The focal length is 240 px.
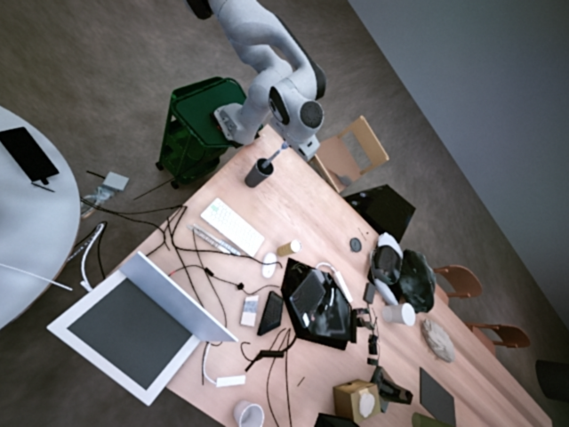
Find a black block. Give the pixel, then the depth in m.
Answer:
[267, 323], 0.963 m

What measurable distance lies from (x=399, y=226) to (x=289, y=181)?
89.9cm

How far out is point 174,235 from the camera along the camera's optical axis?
918 millimetres

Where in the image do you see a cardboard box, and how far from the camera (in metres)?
(348, 395), 0.964 metres

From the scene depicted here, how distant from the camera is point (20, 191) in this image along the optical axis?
737mm

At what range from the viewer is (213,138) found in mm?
1151

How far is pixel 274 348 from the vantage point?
97.3 centimetres

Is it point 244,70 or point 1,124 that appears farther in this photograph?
point 244,70

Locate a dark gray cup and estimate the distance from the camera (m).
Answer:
[250,181], 1.103 m

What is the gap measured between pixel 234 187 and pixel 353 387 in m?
1.016

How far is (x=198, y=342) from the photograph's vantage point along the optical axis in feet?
2.734

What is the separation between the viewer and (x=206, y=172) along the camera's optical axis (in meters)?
1.703

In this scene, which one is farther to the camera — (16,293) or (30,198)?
(30,198)

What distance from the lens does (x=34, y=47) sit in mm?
1549

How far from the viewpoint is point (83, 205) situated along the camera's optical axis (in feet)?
4.656

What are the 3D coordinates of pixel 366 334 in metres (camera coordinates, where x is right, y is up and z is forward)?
(0.429, -0.624, 1.234)

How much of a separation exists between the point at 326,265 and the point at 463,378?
1262 millimetres

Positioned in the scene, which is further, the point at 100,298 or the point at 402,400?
the point at 402,400

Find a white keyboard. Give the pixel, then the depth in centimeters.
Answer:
(241,235), 104.4 centimeters

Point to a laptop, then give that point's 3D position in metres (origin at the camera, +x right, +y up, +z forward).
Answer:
(152, 331), at (-0.418, -0.375, 0.779)

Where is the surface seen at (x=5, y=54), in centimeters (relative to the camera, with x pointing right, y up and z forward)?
(-163.5, 93.4, 146.2)

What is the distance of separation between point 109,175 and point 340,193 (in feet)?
6.584
